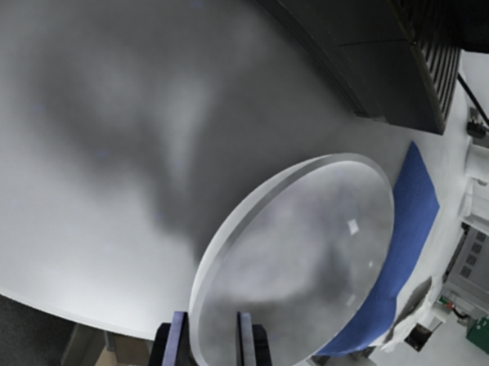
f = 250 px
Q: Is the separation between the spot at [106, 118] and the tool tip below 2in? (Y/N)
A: N
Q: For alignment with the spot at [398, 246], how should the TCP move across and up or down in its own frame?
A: Right: 24.7cm / down: 5.7cm
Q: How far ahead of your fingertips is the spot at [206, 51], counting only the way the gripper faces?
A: Approximately 4.1cm
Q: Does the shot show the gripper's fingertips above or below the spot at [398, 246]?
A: Below
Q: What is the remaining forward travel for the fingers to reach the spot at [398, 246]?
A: Approximately 17.2cm
